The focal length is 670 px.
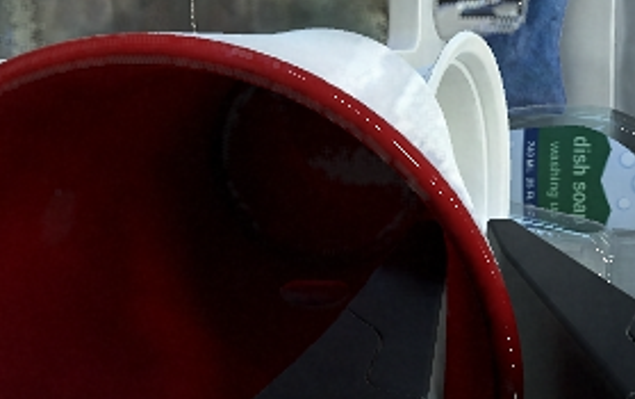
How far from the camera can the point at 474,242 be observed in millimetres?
74

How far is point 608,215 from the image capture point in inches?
15.10

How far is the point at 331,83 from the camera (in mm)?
74

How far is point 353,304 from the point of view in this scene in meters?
0.077

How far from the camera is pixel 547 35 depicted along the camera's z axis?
40.8cm

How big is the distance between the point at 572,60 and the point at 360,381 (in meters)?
0.415

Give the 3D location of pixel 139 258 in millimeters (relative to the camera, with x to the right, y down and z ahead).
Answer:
(-38, 12, 155)

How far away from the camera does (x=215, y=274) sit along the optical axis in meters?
0.176

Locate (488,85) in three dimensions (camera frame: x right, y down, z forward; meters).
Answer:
(0.084, -0.056, 0.314)

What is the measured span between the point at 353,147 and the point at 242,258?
1.70 inches

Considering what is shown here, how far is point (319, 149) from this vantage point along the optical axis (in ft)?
0.618

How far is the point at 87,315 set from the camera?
137 mm

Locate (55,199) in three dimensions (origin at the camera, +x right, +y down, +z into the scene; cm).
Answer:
(-4.5, -0.1, 12.5)

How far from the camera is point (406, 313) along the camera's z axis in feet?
0.242
